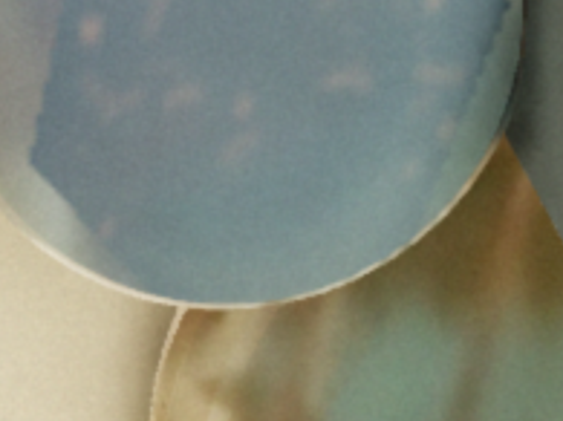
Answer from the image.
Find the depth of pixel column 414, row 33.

It's roughly 0.101 m from the lens.

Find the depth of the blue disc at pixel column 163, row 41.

It's roughly 0.100 m from the lens.

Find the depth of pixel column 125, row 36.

It's roughly 0.100 m from the lens.

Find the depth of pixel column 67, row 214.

It's roughly 0.104 m from the lens.

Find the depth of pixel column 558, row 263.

It's roughly 0.153 m from the lens.

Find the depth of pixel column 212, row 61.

It's roughly 0.101 m from the lens.

